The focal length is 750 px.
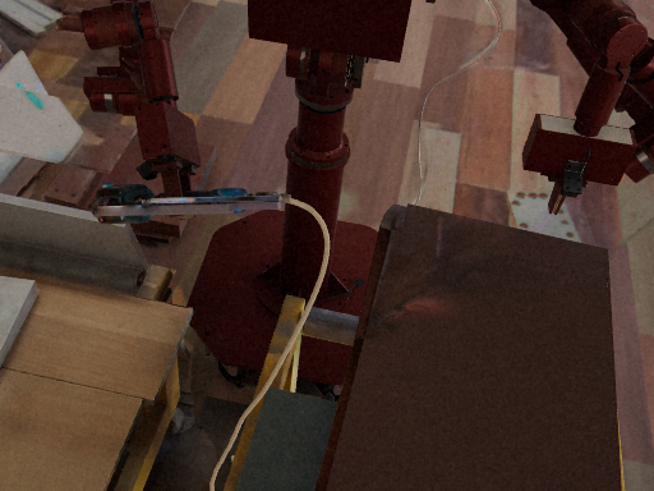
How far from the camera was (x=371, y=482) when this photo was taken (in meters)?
0.857

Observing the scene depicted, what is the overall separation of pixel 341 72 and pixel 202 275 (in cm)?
76.8

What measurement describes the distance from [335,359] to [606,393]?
934 mm

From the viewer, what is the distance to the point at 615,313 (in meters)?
2.348

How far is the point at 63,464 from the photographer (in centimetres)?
116.8

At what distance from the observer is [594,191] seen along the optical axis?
2.773 metres

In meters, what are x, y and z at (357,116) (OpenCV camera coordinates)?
(0.119, -0.508, 2.963)

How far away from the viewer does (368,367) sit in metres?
0.971

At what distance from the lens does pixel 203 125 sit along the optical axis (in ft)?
9.283

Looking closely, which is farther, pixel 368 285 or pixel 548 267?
pixel 368 285

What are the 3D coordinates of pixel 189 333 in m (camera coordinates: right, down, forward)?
(-0.393, 0.250, 2.142)

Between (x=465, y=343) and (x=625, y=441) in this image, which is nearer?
(x=465, y=343)

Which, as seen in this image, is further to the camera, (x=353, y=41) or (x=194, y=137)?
(x=353, y=41)

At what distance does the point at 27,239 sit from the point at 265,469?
688 mm

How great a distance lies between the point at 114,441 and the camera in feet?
3.947

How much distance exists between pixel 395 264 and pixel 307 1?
1.669ft

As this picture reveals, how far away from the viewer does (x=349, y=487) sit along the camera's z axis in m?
0.850
